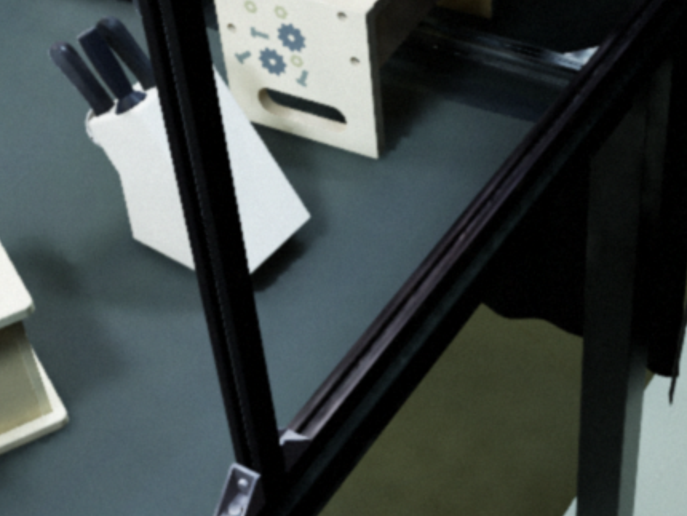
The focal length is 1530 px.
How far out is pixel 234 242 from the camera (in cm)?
76.6

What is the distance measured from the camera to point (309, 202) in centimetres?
110.4

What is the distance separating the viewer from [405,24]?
1.117 m

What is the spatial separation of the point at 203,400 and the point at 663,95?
1.782ft

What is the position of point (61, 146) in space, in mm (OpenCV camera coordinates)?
(-217, -86, 1174)

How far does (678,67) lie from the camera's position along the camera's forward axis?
1353 millimetres

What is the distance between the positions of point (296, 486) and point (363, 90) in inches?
12.26

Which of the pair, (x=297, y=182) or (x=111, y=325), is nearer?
(x=111, y=325)

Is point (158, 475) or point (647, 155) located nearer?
point (158, 475)

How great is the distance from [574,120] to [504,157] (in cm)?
6.2

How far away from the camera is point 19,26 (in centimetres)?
129.7

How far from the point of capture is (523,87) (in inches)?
46.47

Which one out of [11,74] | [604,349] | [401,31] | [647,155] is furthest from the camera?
[604,349]

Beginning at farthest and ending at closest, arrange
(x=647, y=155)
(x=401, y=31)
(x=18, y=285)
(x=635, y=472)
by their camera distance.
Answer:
(x=635, y=472) → (x=647, y=155) → (x=401, y=31) → (x=18, y=285)

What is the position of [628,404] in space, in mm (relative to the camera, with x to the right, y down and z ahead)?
(287, 148, 1555)

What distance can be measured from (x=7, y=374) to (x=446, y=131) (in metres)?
0.394

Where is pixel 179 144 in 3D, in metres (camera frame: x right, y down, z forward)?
(-0.077, -0.053, 0.717)

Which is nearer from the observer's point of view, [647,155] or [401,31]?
[401,31]

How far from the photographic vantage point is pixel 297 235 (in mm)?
1079

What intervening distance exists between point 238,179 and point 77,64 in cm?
13.0

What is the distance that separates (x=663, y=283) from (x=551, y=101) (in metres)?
0.427

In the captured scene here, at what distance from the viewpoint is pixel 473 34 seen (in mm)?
1201

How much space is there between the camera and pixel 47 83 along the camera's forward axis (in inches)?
48.59
